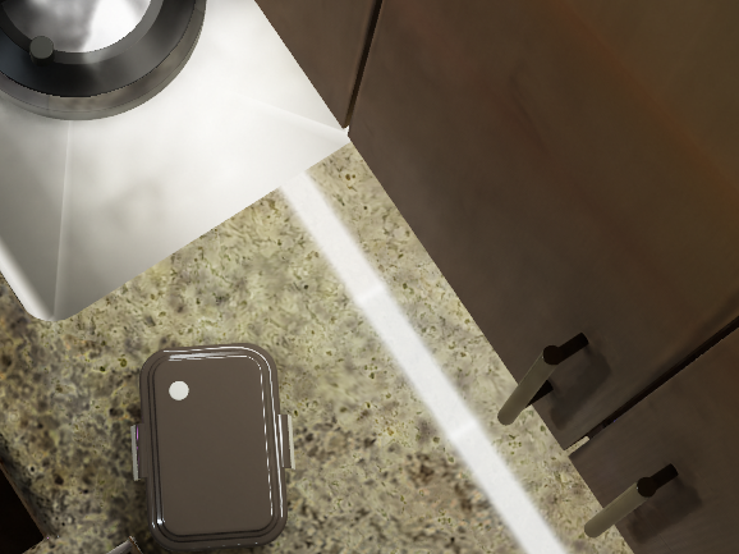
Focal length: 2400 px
What's the z-distance of the food container at (224, 457) from the camera, in cm? Answer in JSON.
Answer: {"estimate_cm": 214}
Kindly provide the distance between the spot at (696, 422) and the food container at (224, 457). Give it in cm. Answer in JSON.
Answer: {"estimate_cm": 88}
Camera distance of the spot at (157, 85), in cm? Answer in JSON.
Answer: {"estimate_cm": 240}
I'd like the distance from the camera to the spot at (348, 538). Give it in cm. Answer in JSON.
Answer: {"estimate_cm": 220}
Tell me the distance from the viewpoint to the spot at (228, 486). Give it in cm. Answer in JSON.
Answer: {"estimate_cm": 213}
I'd like the distance from the camera to the spot at (403, 440). Give it in cm. Answer in JSON.
Answer: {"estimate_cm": 223}
I'm wondering how far the spot at (403, 440) is from the spot at (348, 538). Give it in cm. Answer in JSON.
Answer: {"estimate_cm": 10}
Distance of the spot at (93, 33) from the lens, in cm? Answer in JSON.
Answer: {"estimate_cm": 238}
